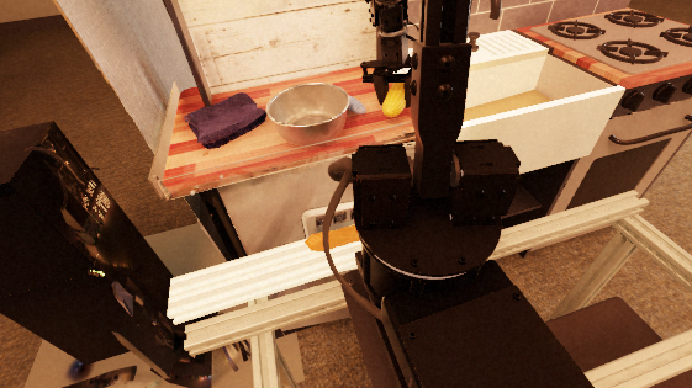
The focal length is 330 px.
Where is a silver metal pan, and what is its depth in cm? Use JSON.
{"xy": [302, 116], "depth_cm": 51.2}
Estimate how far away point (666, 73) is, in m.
0.54
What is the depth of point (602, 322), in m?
0.34
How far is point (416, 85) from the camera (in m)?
0.17
